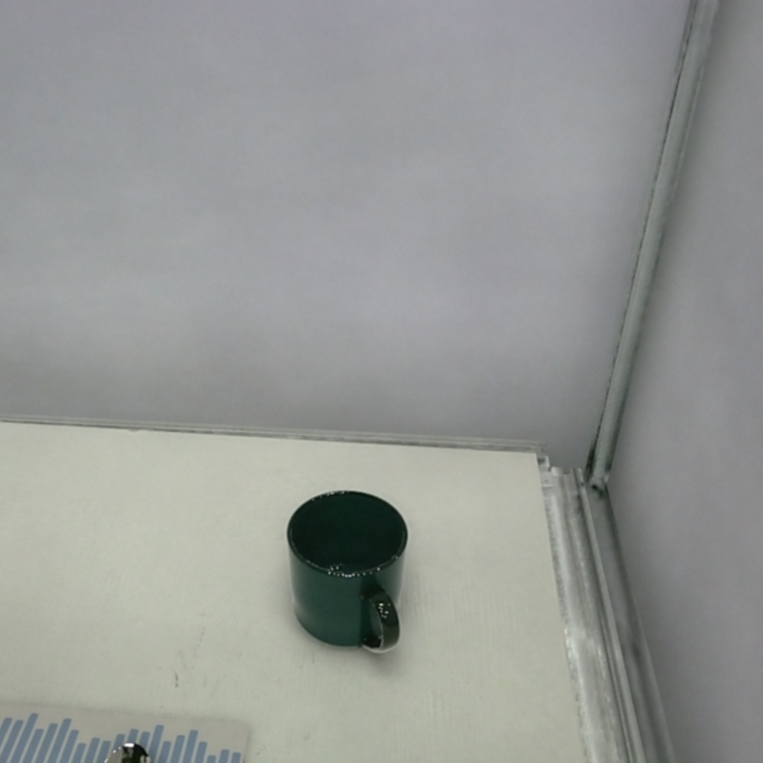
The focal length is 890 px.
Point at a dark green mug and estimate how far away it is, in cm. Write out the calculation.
Location: (327, 530)
Endpoints: (338, 646), (350, 490)
Size in the image = √((350 − 338)² + (646 − 490)²) = 156 px
Physical size ≈ 11.7 cm
Depth = focal length × physical size / size in the image = 890 × 11.7 / 156 = 66.8 cm
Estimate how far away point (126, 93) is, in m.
0.755
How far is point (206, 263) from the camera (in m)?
0.841
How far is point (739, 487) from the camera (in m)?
0.560
